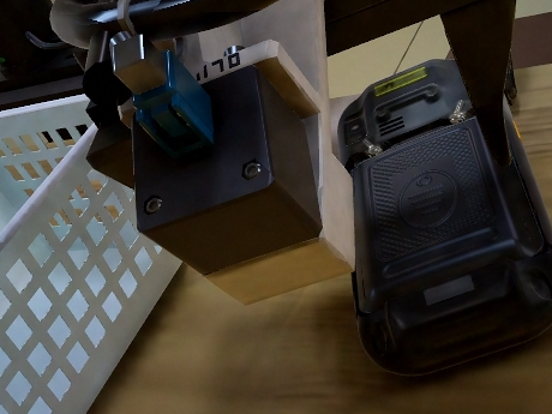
What's the distance to the surface at <265, 150> from the camera position, in millimeters? -> ~161 millimetres.
Which is more close to camera, the black handheld scanner at <417, 331> or the surface at <154, 227>? -> The surface at <154, 227>.
Range to the surface at <310, 129>, in millimeters? -> ~189 millimetres.
How far off is the surface at <271, 37> from whoever took this picture, in millimeters? -> ~203 millimetres.
Which one is more in the foreground, the surface at <9, 78> or the surface at <239, 36>? -> The surface at <239, 36>.
